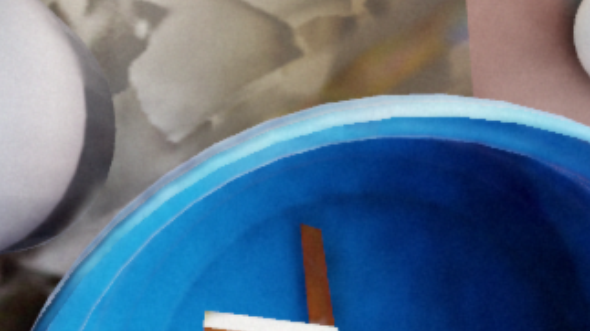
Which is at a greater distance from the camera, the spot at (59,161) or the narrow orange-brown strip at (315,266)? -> The narrow orange-brown strip at (315,266) lies farther out.
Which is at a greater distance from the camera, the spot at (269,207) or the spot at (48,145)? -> The spot at (269,207) lies farther out.
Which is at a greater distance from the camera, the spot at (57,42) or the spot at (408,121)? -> The spot at (57,42) lies farther out.
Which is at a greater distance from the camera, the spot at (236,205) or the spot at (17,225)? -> The spot at (236,205) lies farther out.
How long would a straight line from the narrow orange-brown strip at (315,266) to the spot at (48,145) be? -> roughly 10.9 cm
